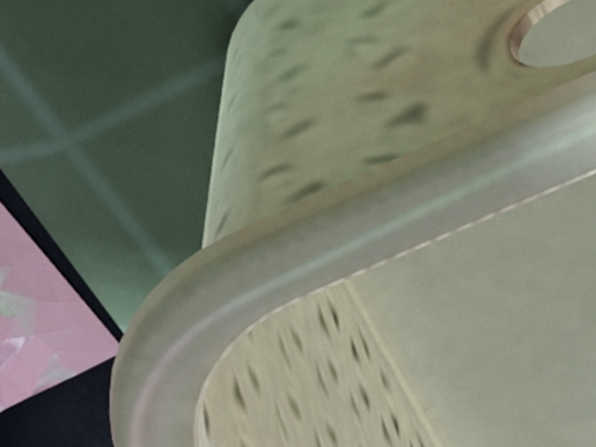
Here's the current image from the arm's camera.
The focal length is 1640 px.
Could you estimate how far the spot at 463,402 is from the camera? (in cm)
It's about 34.6 cm away.
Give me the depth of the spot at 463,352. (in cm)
It's about 33.8 cm away.
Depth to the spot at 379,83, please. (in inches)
Somewhere near 9.2 in.
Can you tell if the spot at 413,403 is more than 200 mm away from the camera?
Yes.
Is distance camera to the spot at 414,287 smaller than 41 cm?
Yes.
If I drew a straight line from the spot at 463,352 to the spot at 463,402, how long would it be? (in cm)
Somewhere around 1.4 cm.
